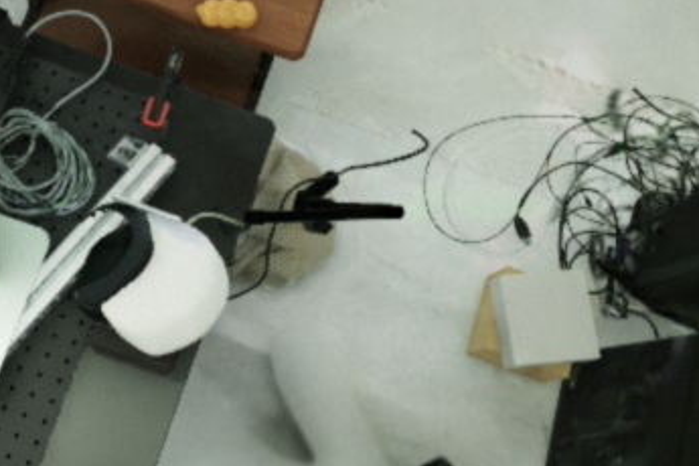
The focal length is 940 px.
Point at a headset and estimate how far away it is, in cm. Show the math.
Location: (173, 260)
Edge pixels: (117, 360), (170, 215)
Span in pixels = sqrt((170 - 117)^2 + (360 - 215)^2) = 154 px
Physical span: about 18.8 cm
Distance from the camera = focal length * physical span / span in pixels = 940 * 18.8 / 154 = 114.8 cm
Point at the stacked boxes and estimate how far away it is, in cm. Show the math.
Location: (548, 308)
Edge pixels: (474, 321), (595, 328)
Span in pixels = sqrt((595 - 474)^2 + (328 - 321)^2) = 121 px
Physical span: about 24.5 cm
Distance from the camera = focal length * physical span / span in pixels = 940 * 24.5 / 121 = 190.3 cm
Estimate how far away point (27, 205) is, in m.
1.18
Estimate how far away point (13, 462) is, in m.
1.12
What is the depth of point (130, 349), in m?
1.12
